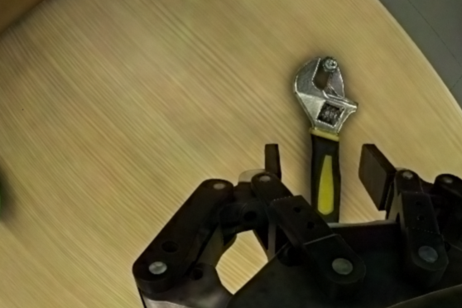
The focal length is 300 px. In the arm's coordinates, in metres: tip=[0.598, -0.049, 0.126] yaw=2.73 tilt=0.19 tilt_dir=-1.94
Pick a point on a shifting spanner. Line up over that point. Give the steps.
Shifting spanner: at (324, 145)
Spot straight below the gripper: (299, 131)
Gap right in the image: about 0.019 m
Gap up in the image: about -0.009 m
Image right, in the arm's axes = (cos(yaw), sin(yaw)) = (cos(2.73), sin(2.73)) = (-0.916, 0.400)
Image up, in the arm's axes = (-sin(yaw), cos(yaw)) = (-0.400, -0.916)
Move = gap right * image right + gap up * image up = 0.019 * (-0.916, 0.400) + (-0.009) * (-0.400, -0.916) = (-0.014, 0.016) m
New position = tip + move = (0.598, -0.049) + (-0.014, 0.016) = (0.584, -0.033) m
Distance to move = sqrt((-0.014)^2 + 0.016^2) = 0.021 m
Lined up before moving (within 0.02 m)? 0.021 >= 0.02, so no
